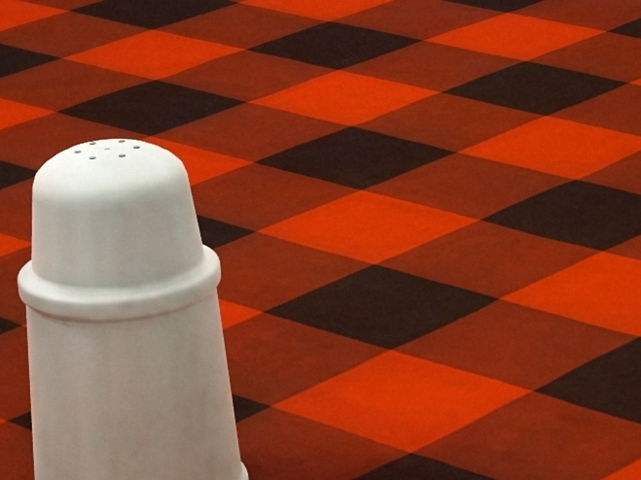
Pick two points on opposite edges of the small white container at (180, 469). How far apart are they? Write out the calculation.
Real span ≈ 3.7 cm
Edge pixels: (28, 354), (221, 328)
Span in pixels = √((221 − 28)² + (354 − 328)²) = 195 px
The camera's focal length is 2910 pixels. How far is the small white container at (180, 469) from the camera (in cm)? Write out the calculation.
Depth = focal length × real span ÷ span in pixels = 2910 × 3.7 ÷ 195 = 55.2 cm
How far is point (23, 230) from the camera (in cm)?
73.9
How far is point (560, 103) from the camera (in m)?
0.829
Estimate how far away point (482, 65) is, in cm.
86.8
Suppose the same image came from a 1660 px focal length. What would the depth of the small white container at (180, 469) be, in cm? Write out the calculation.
Depth = focal length × real span ÷ span in pixels = 1660 × 3.7 ÷ 195 = 31.5 cm
